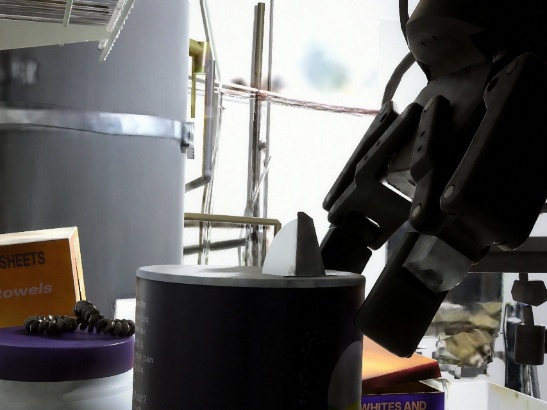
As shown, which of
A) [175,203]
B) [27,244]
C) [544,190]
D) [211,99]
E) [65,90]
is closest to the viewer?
[544,190]

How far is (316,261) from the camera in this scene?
30.5 cm

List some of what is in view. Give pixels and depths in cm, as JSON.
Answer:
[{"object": "coiled hair ties", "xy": [63, 325], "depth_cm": 49.8}]

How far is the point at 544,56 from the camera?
30.6cm

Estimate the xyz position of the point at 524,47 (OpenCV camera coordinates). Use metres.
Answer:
(0.089, -0.056, 0.304)

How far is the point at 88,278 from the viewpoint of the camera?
137.9 cm

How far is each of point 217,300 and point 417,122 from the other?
0.385 ft

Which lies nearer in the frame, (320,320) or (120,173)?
(320,320)

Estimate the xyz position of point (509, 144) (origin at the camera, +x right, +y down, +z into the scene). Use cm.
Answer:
(7.2, -1.9, 26.4)

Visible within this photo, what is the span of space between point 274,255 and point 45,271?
397 mm

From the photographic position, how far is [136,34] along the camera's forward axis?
56.11 inches

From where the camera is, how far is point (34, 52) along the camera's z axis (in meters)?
1.363

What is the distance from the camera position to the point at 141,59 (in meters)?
1.433

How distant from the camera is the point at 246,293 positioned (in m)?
0.279

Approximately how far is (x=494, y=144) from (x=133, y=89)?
3.969ft

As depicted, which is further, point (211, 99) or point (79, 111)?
point (211, 99)

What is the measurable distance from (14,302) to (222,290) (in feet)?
1.387

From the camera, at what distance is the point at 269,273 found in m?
0.310
